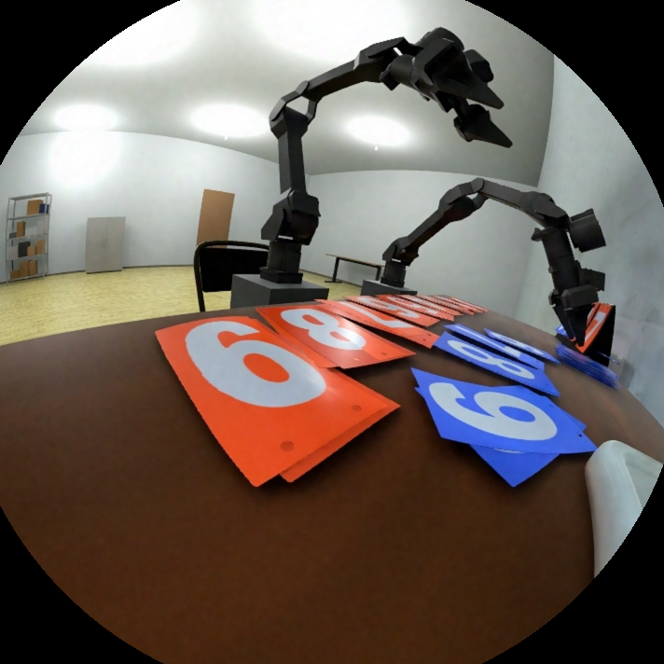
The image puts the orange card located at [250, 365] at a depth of 0.131 meters.
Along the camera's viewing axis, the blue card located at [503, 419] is 0.122 meters out.
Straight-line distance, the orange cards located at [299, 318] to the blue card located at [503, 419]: 0.194 meters.
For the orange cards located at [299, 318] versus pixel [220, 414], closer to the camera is pixel [220, 414].
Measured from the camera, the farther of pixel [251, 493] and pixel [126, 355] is pixel [126, 355].
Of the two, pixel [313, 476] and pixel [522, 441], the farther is pixel [522, 441].
